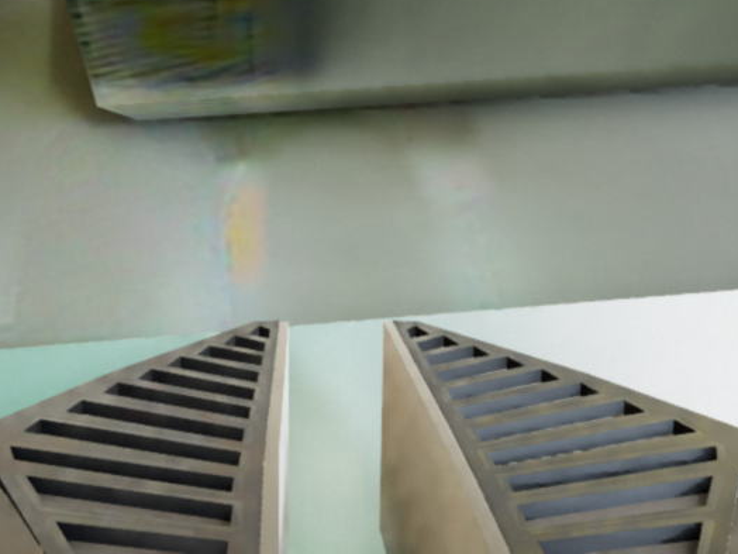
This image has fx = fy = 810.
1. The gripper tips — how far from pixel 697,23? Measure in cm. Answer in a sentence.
The straight-line distance between the gripper tips and pixel 697,23 is 11.3cm.
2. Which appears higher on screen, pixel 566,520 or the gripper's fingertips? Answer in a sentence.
The gripper's fingertips are higher in the image.
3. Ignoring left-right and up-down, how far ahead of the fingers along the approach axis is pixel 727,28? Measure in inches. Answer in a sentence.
The fingertips would draw even with pixel 727,28 after a forward move of 2.7in.
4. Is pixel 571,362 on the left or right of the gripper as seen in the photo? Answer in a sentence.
The lateral correction needed for pixel 571,362 is to the right.
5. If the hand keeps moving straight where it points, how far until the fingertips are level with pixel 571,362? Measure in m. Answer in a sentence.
The remaining forward travel before the fingers are even with pixel 571,362 is 0.044m.
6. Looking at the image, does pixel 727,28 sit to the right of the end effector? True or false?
True
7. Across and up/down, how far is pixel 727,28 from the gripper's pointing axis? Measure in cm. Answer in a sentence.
The in-plane displacement from the gripper axis to pixel 727,28 amounts to 7.9cm right and 5.5cm up.
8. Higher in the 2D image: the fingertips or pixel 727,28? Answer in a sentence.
Pixel 727,28 is higher in the 2D image.
